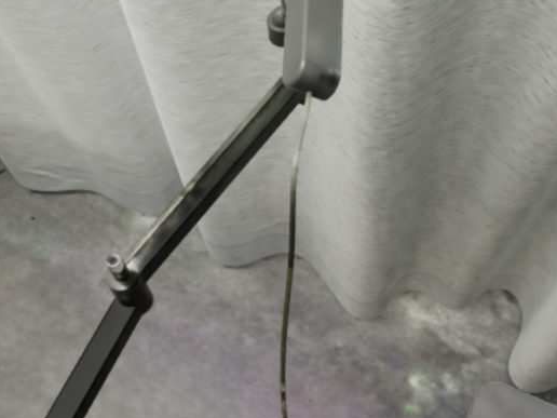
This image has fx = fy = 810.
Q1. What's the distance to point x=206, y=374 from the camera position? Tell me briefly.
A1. Close to 5.6 feet.

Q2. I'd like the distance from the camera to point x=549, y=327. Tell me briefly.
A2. Estimated at 4.3 feet.

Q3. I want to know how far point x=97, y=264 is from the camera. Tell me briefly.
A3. That's 6.0 feet.

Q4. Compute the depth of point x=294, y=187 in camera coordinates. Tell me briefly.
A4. 1.9 feet or so.

